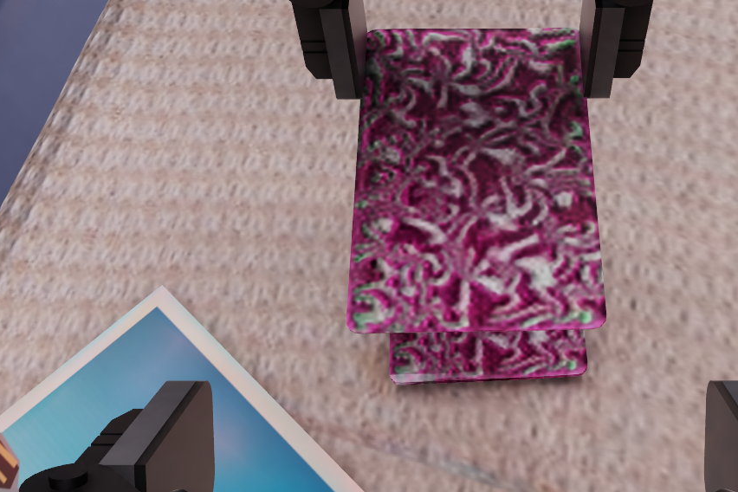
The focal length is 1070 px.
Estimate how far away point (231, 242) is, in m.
0.337
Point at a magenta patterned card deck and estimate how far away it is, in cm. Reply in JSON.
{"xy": [509, 242], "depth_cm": 24.6}
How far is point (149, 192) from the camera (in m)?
0.348
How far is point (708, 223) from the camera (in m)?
0.340
